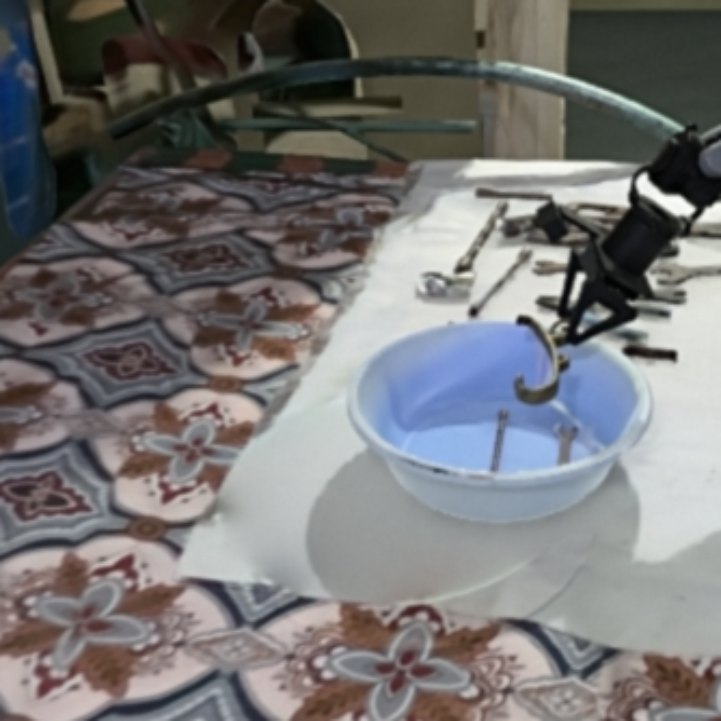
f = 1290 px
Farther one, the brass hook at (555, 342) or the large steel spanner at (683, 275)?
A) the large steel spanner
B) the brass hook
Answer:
A)
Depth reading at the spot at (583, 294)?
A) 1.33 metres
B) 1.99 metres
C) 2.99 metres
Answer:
A)
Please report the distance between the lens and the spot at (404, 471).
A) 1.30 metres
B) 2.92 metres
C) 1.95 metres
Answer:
A)
